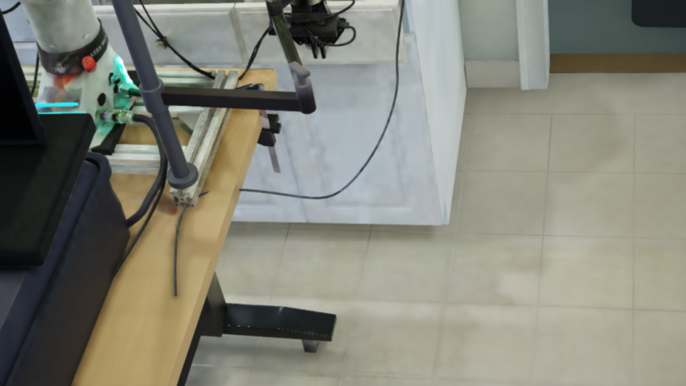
Query: In this picture, how far from the camera is the thin cord at (117, 269), in centimetres? Reply in plain English.
Result: Relative to the camera, the thin cord at (117, 269) sits at a depth of 191 cm.
Query: What is the distance between the camera and the thick cord at (161, 169), in centimetres? Reply in plain English.
Result: The z-distance from the camera to the thick cord at (161, 169) is 199 cm.
Query: Could you work out the distance between point (660, 217) and the thick cord at (161, 169), in centimetres? Reply in plain English.
Result: The estimated distance from the thick cord at (161, 169) to point (660, 217) is 148 cm.
Query: From the camera, how far is point (158, 82), in centimetres? Reply in plain English.
Result: Relative to the camera, point (158, 82) sits at a depth of 183 cm.
Query: What's the distance from my viewpoint to point (340, 158), in centimetres? Reply in plain English.
Result: Point (340, 158) lies at roughly 281 cm from the camera.
Query: Find the distance between point (258, 232) and the camera. Use centimetres. Reply in plain English.
Result: The camera sees point (258, 232) at a depth of 314 cm.
Query: Where along the depth axis is point (660, 217), counting from the camera, in centimetres? Reply in plain English.
Result: Point (660, 217) appears at a camera distance of 297 cm.
Query: what is distance of point (561, 171) to the camera
Use centimetres. Reply in plain English.
Result: The distance between the lens and point (561, 171) is 313 cm.
